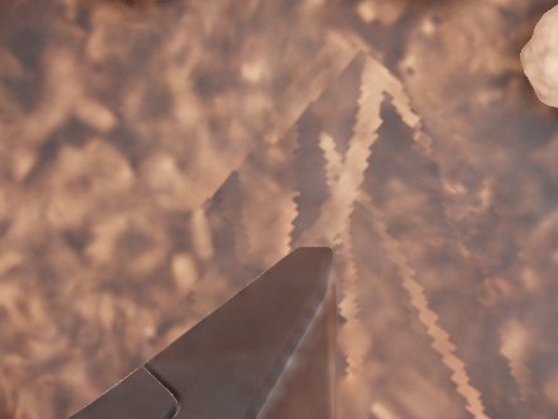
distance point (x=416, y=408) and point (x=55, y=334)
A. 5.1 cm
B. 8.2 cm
B
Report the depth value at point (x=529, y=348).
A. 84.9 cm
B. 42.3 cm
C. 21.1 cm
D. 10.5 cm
C
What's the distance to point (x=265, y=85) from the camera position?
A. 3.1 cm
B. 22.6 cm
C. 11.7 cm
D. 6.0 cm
B
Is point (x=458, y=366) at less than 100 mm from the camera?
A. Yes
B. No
B
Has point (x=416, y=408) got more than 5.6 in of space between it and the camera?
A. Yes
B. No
A
